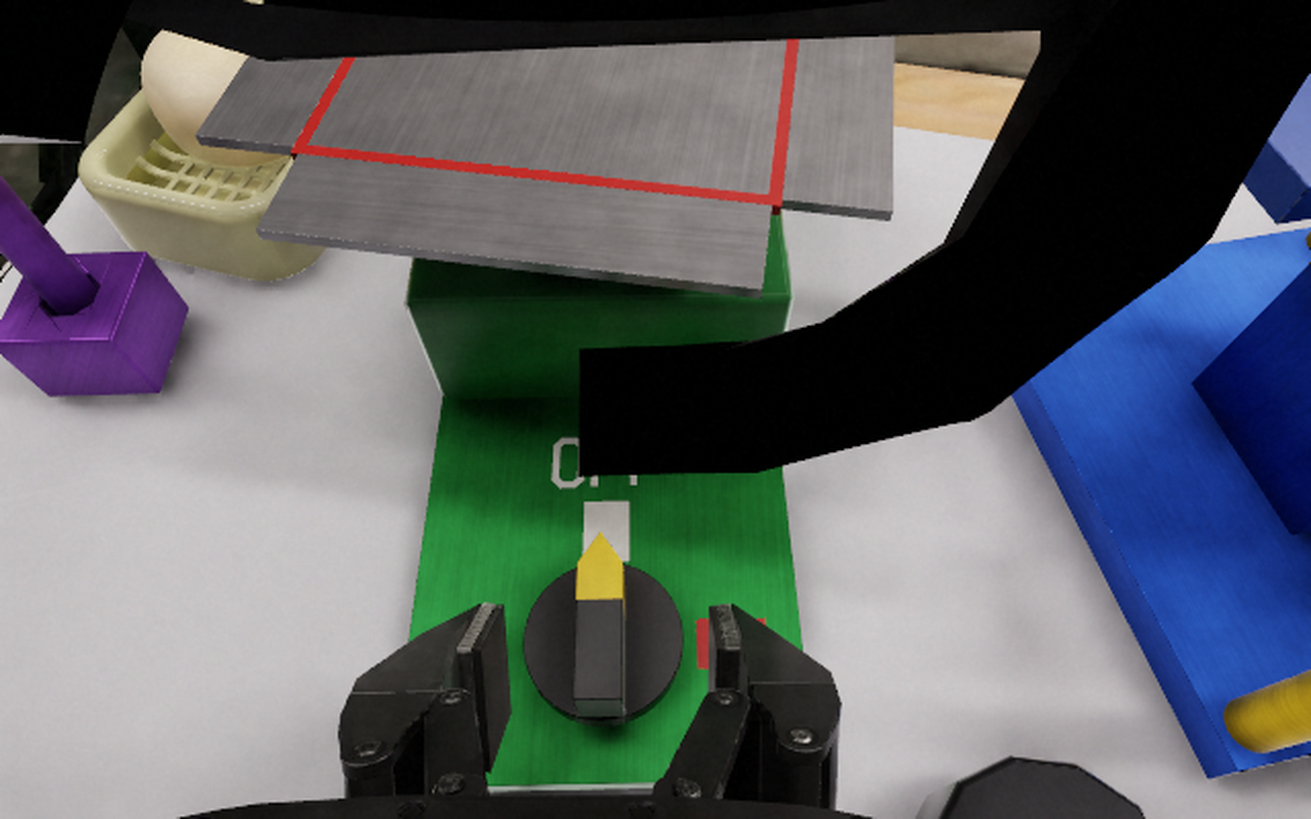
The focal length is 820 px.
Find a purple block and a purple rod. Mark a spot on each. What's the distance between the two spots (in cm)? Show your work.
Purple block: at (72, 357), depth ≈ 26.9 cm
Purple rod: at (58, 273), depth ≈ 26.1 cm
Gap across the image ≈ 2.6 cm
Depth gap = 26.9 - 26.1 = 0.8 cm
Distance = √(gap across the image² + depth gap²) = √(2.6² + 0.8²) = 2.7 cm
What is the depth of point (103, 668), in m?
0.240
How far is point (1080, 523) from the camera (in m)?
0.261
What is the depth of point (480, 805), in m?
0.080
